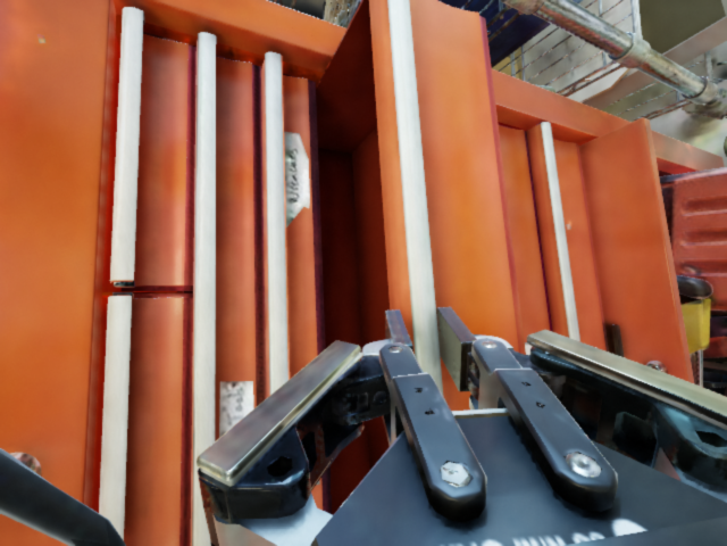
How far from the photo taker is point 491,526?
65mm

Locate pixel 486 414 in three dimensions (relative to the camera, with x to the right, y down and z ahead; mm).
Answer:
(33, 38, 95)

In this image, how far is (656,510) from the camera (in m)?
0.066

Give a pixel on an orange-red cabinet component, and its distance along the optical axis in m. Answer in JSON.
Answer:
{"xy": [627, 197], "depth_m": 0.394}

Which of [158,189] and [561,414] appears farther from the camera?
[158,189]

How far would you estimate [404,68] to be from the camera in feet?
0.596

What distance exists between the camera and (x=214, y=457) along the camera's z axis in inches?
2.95

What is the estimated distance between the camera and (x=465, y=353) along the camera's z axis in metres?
0.134

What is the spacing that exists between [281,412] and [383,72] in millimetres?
178

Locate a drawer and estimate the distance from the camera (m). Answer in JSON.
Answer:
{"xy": [142, 389], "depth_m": 0.210}

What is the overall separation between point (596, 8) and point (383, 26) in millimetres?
693

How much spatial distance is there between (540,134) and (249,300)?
13.68 inches

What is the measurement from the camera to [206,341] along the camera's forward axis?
8.47 inches

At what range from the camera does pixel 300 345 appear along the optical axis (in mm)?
261

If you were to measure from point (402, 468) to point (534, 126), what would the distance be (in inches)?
16.24

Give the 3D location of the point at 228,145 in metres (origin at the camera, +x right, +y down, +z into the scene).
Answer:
(-0.099, -0.094, 0.261)

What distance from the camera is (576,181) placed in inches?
16.71

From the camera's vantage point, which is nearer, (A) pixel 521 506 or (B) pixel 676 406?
(A) pixel 521 506

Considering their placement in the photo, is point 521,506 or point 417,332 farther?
point 417,332
